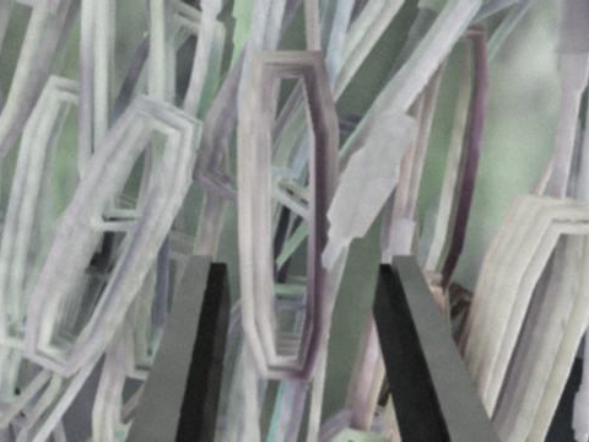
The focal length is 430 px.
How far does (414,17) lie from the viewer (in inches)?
4.45

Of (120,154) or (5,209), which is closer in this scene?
(120,154)

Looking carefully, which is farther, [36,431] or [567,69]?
[36,431]

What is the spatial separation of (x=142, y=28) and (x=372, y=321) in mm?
102

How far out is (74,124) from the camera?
124mm

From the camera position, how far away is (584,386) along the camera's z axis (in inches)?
6.46

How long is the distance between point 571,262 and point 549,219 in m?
0.014

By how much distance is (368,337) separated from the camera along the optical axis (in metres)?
0.119

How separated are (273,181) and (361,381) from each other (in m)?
0.059

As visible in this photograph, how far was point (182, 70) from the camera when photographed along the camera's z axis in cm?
11.8

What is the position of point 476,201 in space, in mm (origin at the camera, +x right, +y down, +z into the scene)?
(53, -6, 127)

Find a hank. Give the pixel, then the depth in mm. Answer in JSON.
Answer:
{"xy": [303, 361], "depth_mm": 101}

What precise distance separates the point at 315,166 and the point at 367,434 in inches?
2.90

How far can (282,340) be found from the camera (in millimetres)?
109

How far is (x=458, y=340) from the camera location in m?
0.139

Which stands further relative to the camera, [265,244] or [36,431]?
[36,431]

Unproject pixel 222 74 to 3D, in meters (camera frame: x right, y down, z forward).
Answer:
(-0.020, -0.040, 0.117)

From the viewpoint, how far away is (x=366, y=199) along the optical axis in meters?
0.062
